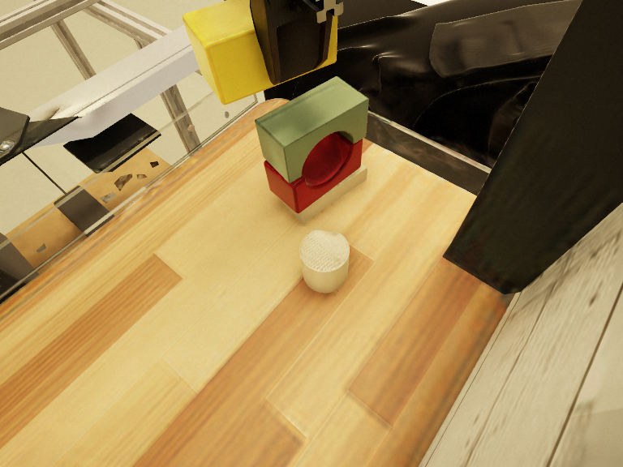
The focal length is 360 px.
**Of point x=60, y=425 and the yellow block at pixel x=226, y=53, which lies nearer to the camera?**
yellow block at pixel x=226, y=53

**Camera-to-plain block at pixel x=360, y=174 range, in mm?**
256

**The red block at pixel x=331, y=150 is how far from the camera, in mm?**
242

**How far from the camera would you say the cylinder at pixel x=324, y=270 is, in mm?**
197

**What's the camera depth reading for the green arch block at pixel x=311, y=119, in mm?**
198

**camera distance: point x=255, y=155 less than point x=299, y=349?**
No

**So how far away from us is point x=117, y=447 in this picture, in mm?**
183

